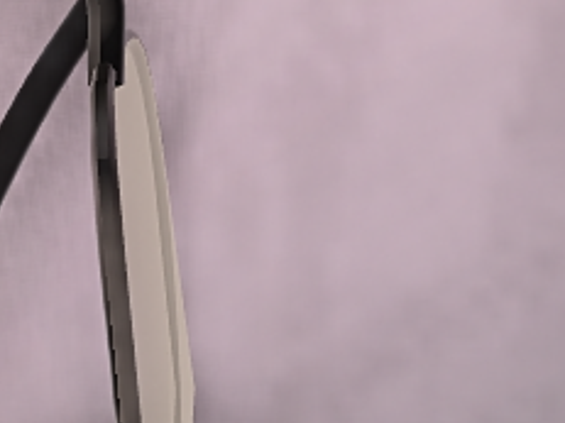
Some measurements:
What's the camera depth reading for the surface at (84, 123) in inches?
I'd estimate 4.1 inches.

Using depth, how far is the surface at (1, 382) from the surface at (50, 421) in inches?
roughly 0.2 inches

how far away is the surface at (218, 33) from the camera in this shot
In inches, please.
That's 4.0 inches.

